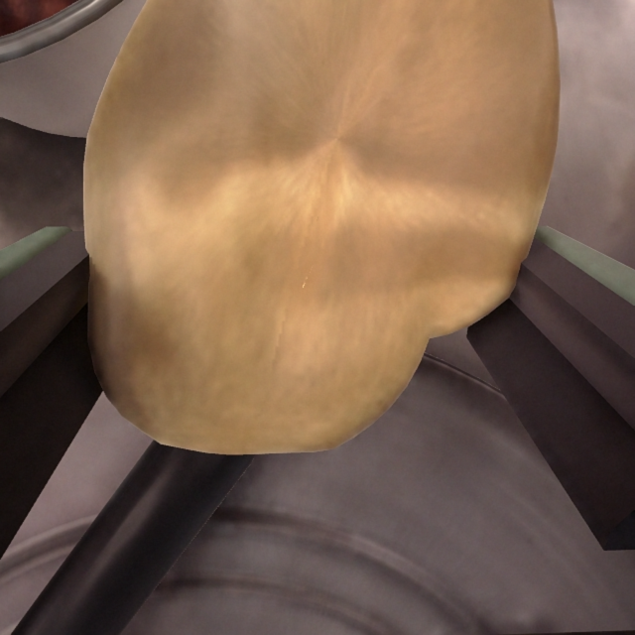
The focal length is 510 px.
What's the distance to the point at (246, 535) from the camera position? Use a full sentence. The point at (246, 535) is at a depth of 165 mm.
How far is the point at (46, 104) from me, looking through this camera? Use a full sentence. In this image, the depth of the point at (46, 104) is roughly 134 mm.
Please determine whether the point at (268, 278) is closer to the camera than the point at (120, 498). yes
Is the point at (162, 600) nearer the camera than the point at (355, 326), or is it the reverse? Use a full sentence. Between the point at (162, 600) and the point at (355, 326), the one closer to the camera is the point at (355, 326).
